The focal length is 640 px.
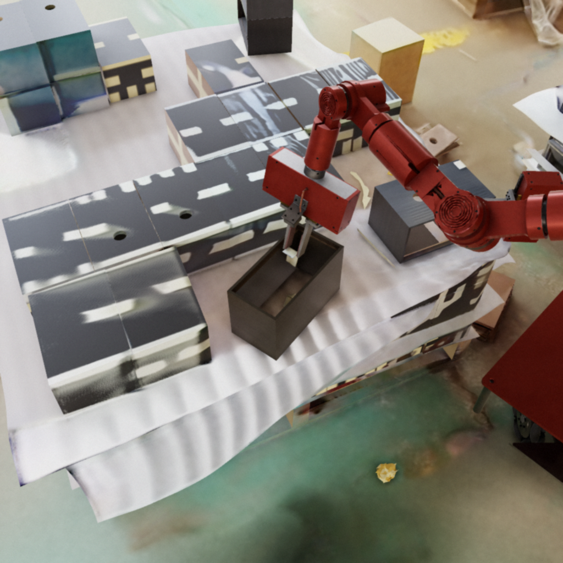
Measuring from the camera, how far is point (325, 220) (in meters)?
1.091

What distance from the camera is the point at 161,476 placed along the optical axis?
1.182 meters

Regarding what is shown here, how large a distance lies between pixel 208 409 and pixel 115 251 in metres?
0.359

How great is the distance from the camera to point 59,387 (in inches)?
42.21

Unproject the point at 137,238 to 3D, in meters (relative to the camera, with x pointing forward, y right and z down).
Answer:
(1.270, -0.285, -0.085)

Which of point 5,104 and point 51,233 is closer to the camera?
point 51,233

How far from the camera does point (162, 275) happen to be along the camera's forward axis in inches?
47.44

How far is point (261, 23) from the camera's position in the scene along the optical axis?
181.2 cm

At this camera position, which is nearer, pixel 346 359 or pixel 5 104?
pixel 346 359

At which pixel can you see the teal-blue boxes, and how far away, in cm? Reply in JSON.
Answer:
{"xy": [94, 94], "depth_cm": 167.4}

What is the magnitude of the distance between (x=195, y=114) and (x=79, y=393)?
28.91 inches

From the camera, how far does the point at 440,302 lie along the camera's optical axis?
147.3cm

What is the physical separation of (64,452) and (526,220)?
32.74 inches

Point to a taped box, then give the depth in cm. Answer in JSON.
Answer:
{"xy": [189, 204], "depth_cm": 132.9}

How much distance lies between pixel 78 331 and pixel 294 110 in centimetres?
74.9

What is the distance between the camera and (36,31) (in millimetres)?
1546

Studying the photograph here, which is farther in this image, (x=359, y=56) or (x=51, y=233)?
(x=359, y=56)

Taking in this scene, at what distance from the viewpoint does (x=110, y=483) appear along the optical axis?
1.178 meters

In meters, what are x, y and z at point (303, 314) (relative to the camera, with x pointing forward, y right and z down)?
(1.214, 0.041, 0.063)
